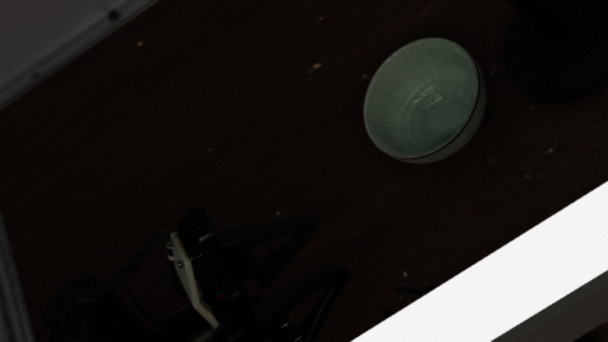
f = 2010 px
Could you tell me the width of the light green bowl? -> Approximately 0.11 meters
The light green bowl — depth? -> Approximately 1.73 meters
